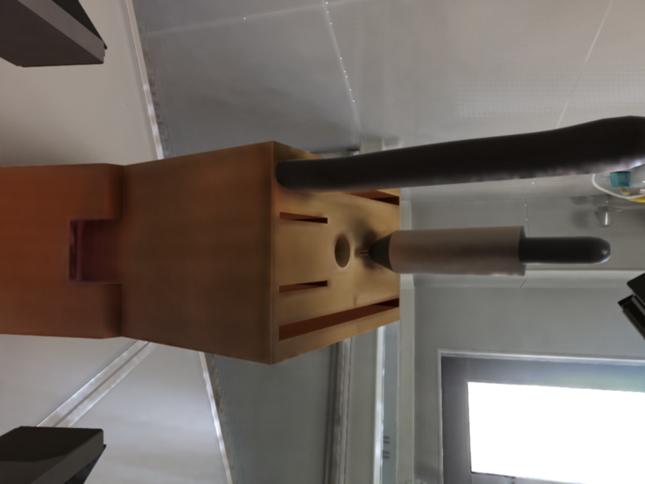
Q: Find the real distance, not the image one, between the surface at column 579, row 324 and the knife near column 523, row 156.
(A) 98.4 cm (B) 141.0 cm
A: B
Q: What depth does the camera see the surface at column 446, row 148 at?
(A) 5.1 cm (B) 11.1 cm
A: B
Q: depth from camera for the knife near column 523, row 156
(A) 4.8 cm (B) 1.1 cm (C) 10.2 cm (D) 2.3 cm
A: C
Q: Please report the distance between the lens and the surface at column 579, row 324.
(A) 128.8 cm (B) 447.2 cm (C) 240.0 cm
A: A
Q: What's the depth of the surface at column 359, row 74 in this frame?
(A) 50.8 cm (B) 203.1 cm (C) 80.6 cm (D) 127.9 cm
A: C
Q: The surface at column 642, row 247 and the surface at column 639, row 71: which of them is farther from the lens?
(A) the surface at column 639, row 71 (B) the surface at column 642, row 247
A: B
